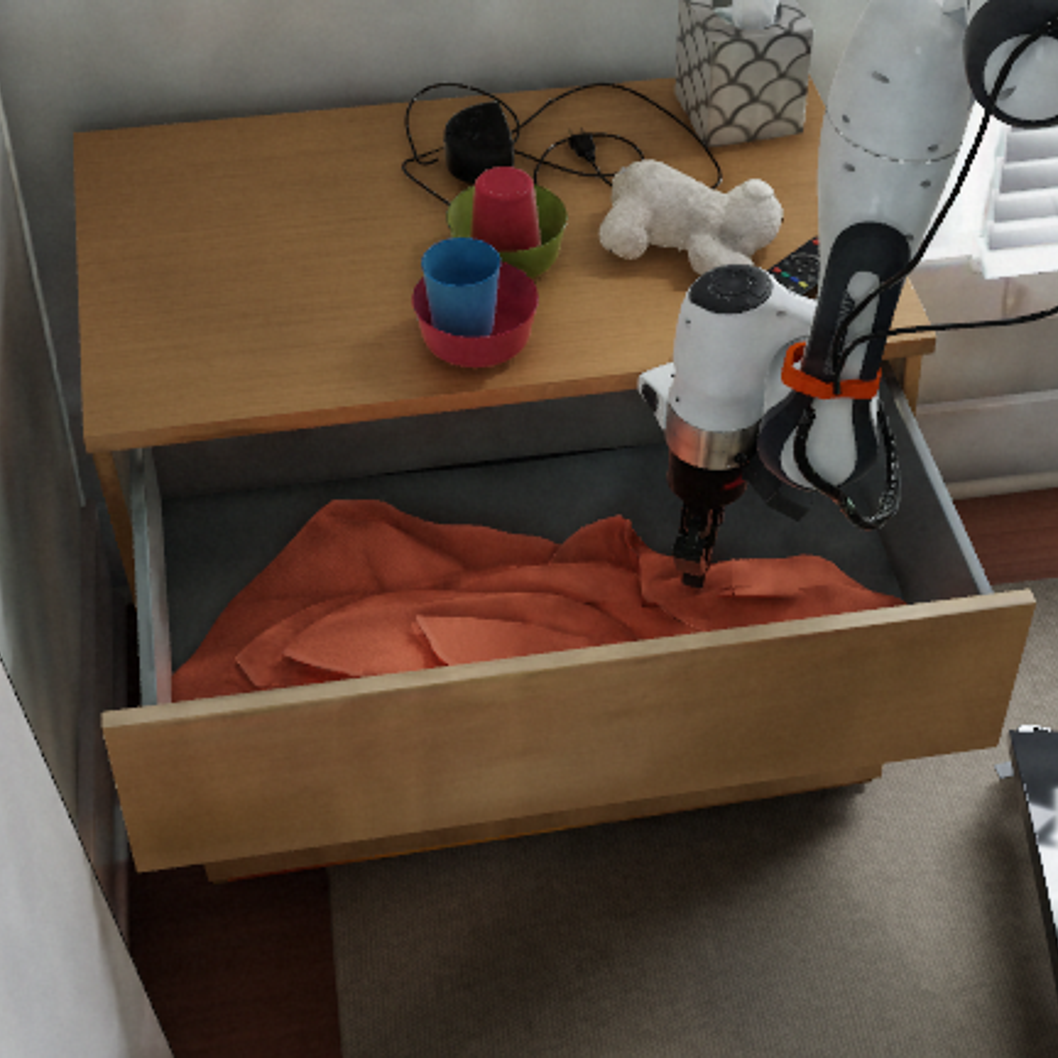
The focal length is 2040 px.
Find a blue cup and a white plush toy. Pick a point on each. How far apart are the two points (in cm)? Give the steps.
Blue cup: at (459, 290), depth ≈ 186.1 cm
White plush toy: at (721, 224), depth ≈ 199.5 cm
Difference across the image ≈ 25.7 cm
Depth difference = 199.5 − 186.1 = 13.4 cm
Straight-line distance = √(difference across the image² + depth difference²) = √(25.7² + 13.4²) = 29.0 cm
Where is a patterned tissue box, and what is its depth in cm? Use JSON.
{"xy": [745, 47], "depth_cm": 208.8}
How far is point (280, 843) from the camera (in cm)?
181.1
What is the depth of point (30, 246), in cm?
228.5
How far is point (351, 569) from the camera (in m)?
1.980
